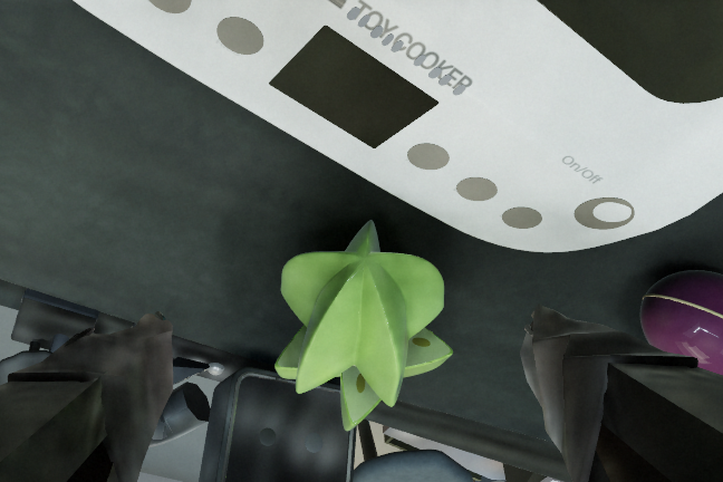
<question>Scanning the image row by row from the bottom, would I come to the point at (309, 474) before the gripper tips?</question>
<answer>Yes</answer>
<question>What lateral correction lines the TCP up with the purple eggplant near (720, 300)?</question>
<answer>Right 4 inches</answer>
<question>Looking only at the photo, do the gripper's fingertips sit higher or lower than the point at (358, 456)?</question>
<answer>Higher</answer>
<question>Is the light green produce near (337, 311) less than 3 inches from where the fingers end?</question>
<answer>Yes</answer>
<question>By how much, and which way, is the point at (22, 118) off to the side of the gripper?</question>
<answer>Left 3 inches</answer>
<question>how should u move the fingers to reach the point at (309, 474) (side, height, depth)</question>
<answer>Left 0 inches, down 4 inches and forward 2 inches</answer>
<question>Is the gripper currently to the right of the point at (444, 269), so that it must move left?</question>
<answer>No</answer>
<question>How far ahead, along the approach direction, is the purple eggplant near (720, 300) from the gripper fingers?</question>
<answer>~2 inches</answer>
